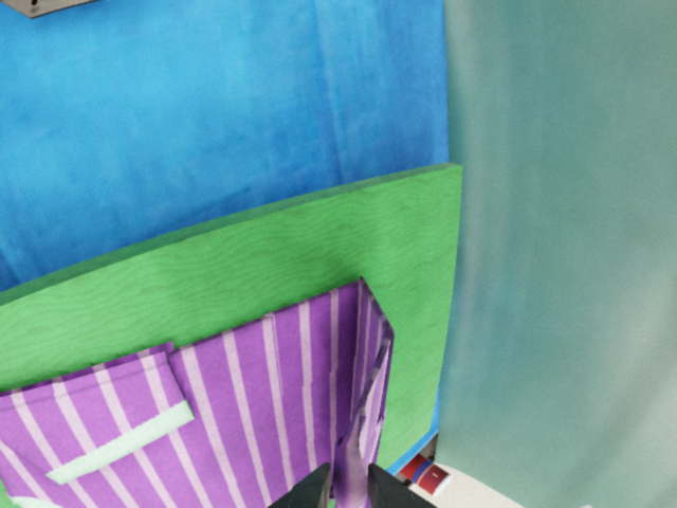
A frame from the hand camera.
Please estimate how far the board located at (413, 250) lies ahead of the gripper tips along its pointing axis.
Roughly 14.6 centimetres
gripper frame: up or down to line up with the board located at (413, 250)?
Up
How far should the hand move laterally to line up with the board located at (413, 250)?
Right 6.0 centimetres
